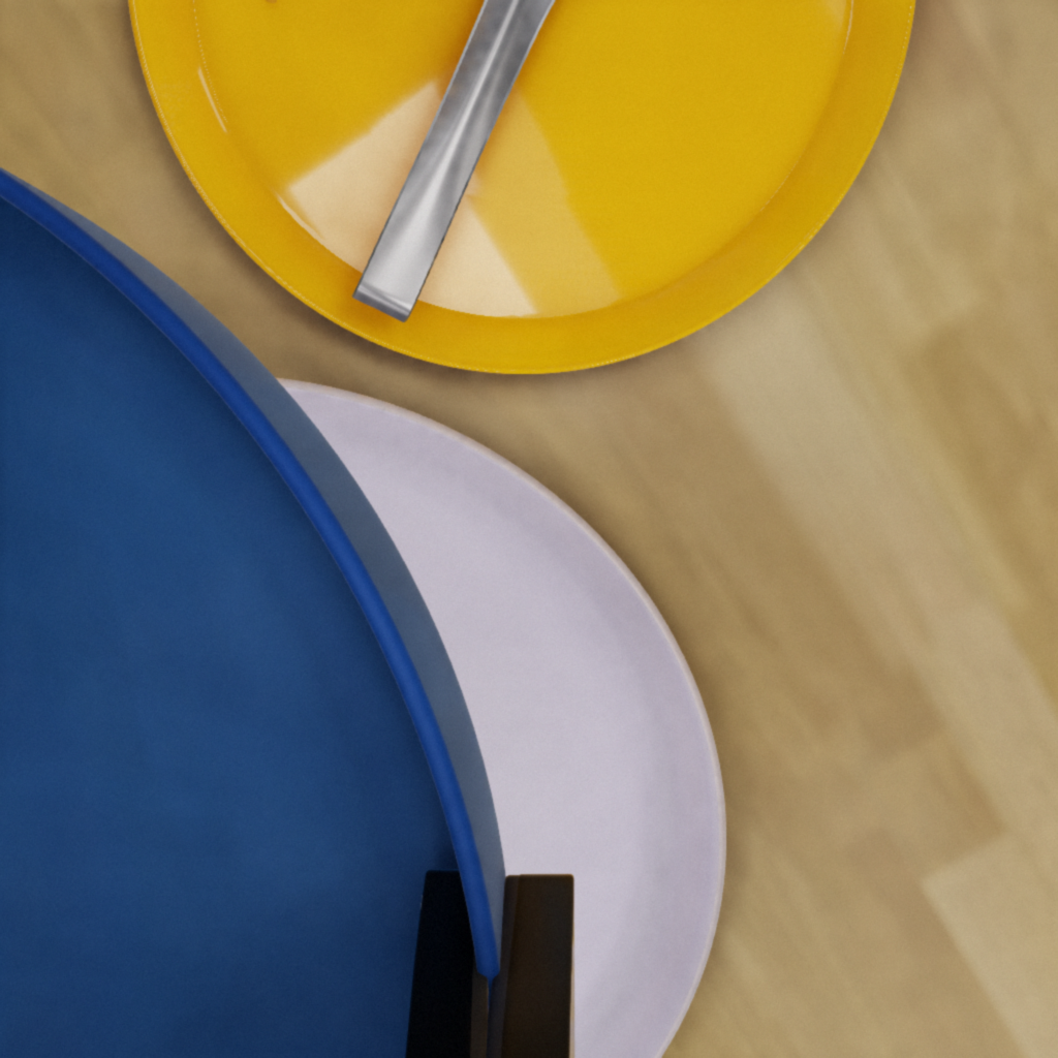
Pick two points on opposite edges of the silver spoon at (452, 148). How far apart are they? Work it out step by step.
True size ≈ 1.3 cm
Endpoints: (425, 136), (478, 160)
Size in pixels = √((478 − 425)² + (160 − 136)²) = 58 px
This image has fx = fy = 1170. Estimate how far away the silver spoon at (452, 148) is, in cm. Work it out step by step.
Depth = focal length × true size ÷ size in pixels = 1170 × 1.3 ÷ 58 = 26.2 cm
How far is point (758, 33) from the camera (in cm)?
27.4
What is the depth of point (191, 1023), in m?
0.138
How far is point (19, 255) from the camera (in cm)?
12.5
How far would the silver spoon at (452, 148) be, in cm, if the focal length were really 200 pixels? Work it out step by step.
Depth = focal length × true size ÷ size in pixels = 200 × 1.3 ÷ 58 = 4.5 cm
